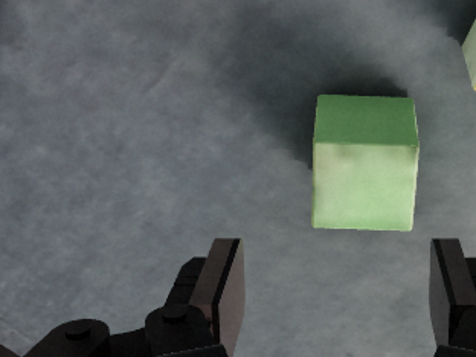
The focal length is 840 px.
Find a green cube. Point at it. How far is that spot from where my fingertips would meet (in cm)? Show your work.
Where the fingertips would meet: pixel (336, 278), depth ≈ 21.4 cm
Green cube: pixel (380, 164), depth ≈ 27.8 cm
Forward = object depth - fingertip depth = 27.8 - 21.4 = 6.4 cm
Right of the fingertips ≈ 1.4 cm
Down from the fingertips ≈ -2.6 cm
Distance = √(forward² + right² + down²) = √(6.4² + 1.4² + (-2.6)²) = 7.0 cm
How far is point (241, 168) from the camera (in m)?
0.321
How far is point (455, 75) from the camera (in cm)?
30.2
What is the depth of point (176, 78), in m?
0.303
